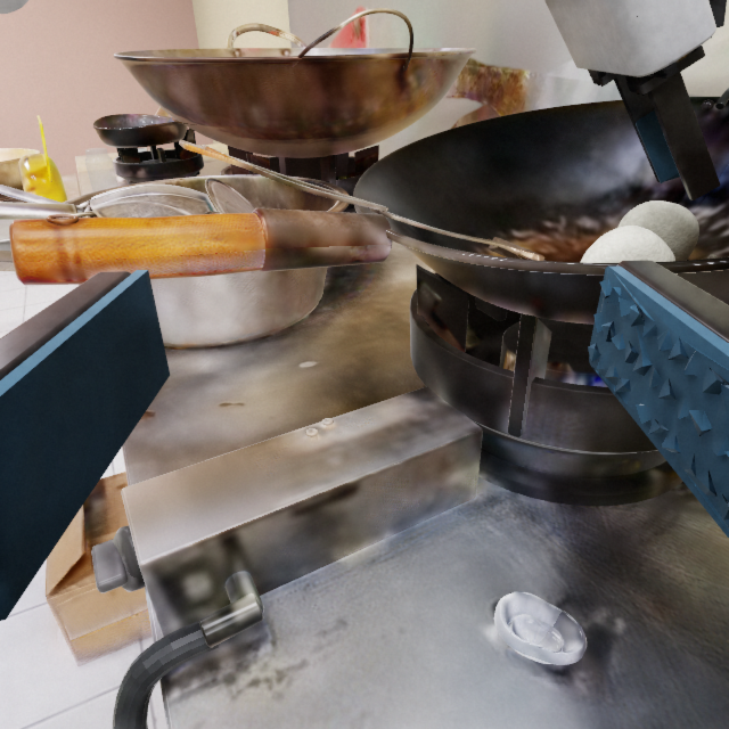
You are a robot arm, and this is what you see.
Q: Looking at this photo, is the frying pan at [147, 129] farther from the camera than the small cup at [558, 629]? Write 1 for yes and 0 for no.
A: 1
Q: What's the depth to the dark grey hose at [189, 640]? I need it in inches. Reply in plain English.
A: The depth of the dark grey hose at [189, 640] is 11.9 inches.
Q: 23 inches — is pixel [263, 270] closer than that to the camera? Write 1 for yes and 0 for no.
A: 1
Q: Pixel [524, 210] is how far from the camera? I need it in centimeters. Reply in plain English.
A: The estimated depth of pixel [524, 210] from the camera is 55.1 centimeters.
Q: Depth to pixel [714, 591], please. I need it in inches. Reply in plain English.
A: Pixel [714, 591] appears at a camera distance of 14.1 inches.
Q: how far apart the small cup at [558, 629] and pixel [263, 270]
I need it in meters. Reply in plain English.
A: Measured point to point, the small cup at [558, 629] and pixel [263, 270] are 0.272 meters apart.
